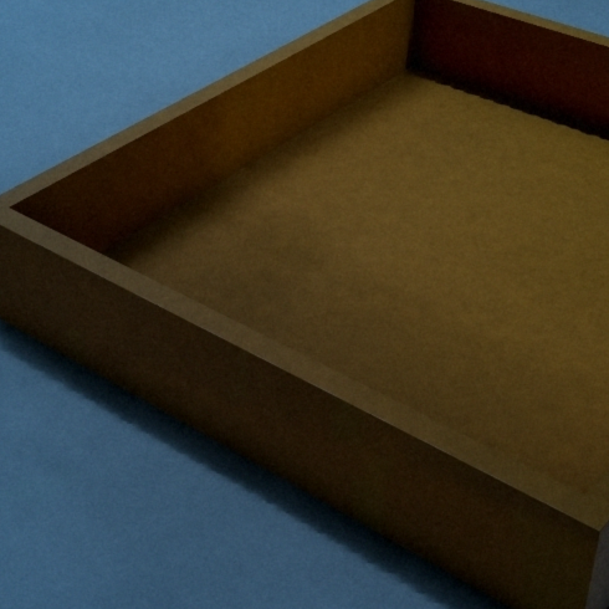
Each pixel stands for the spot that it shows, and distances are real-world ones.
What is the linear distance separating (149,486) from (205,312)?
0.050 metres

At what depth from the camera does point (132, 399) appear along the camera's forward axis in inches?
14.98

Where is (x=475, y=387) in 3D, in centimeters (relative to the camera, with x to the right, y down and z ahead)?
(5.0, 2.4, 37.8)

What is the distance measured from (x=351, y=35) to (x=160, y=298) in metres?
0.192

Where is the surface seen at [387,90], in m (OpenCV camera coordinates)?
(0.034, -0.088, 0.532)

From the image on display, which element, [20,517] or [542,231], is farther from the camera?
[542,231]

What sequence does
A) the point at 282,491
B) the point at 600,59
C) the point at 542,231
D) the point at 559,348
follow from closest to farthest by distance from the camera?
the point at 282,491 → the point at 559,348 → the point at 542,231 → the point at 600,59

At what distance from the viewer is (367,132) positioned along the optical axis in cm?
50.3

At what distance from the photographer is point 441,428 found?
0.311 meters

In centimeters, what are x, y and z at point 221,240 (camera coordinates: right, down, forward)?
(-2.8, -2.2, 44.1)

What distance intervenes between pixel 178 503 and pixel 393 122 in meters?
0.218

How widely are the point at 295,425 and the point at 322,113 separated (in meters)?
0.203

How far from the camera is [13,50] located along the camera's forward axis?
0.573 meters

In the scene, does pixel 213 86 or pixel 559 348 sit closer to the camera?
pixel 559 348

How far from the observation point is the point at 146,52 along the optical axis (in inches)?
22.49

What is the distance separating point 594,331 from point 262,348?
4.71 inches

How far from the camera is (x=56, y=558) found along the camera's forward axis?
329 mm

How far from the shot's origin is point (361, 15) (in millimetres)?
508

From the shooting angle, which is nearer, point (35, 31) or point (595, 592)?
point (595, 592)

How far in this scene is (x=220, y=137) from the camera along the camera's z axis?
46.3 cm

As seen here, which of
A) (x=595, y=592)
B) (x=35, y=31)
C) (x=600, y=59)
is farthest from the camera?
(x=35, y=31)

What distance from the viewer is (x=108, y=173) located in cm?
42.2

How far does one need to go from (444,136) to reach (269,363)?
0.198 m
